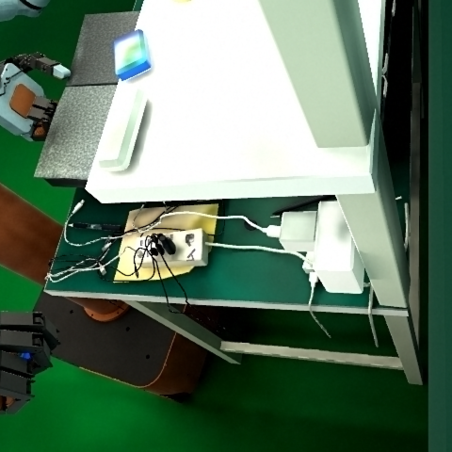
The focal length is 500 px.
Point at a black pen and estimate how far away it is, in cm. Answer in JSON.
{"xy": [309, 202], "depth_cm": 80.0}
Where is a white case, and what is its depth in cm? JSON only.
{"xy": [113, 144], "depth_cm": 41.9}
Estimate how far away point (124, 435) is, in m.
1.566
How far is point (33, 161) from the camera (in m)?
2.335
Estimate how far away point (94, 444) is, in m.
1.593
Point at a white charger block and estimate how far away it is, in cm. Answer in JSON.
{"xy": [308, 268], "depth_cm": 73.5}
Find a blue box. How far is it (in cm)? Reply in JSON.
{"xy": [126, 65], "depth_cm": 45.9}
